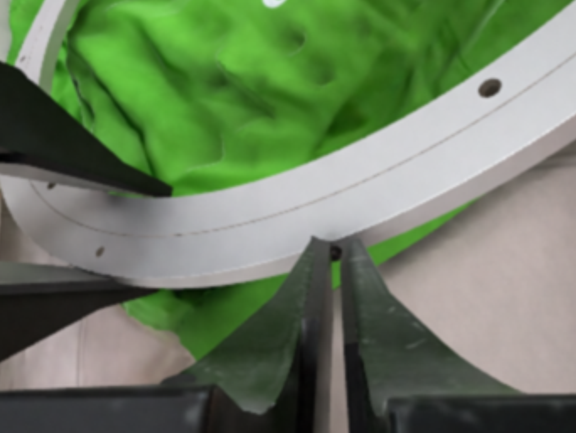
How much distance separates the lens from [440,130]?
147mm

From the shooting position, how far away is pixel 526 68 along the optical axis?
14.0cm

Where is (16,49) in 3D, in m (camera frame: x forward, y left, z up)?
(0.462, 0.199, 0.123)

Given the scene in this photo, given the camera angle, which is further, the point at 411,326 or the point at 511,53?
the point at 511,53

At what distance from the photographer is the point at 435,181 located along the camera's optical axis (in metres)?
0.141

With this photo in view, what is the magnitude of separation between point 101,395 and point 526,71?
13.0 cm

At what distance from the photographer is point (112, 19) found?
37.8cm

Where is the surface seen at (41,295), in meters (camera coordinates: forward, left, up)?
(0.181, 0.069, -0.022)

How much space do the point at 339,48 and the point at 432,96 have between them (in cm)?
6.3

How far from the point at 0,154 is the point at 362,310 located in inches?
4.79

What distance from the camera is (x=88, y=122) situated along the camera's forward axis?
39.8 cm

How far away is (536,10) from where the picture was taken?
27.5 cm

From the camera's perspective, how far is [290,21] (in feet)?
1.184

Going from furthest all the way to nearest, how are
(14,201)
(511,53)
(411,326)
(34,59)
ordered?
(34,59) → (14,201) → (511,53) → (411,326)

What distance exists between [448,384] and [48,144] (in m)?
0.141

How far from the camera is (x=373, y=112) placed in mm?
351

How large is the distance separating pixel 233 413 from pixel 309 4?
0.335 meters

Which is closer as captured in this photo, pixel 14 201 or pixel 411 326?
pixel 411 326

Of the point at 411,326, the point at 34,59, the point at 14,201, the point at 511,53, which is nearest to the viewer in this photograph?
the point at 411,326

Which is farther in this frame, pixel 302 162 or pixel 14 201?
pixel 302 162

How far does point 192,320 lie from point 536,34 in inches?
9.87

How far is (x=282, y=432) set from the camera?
0.241ft

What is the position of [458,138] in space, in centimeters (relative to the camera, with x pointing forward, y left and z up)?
(14.2, -4.0, 1.8)
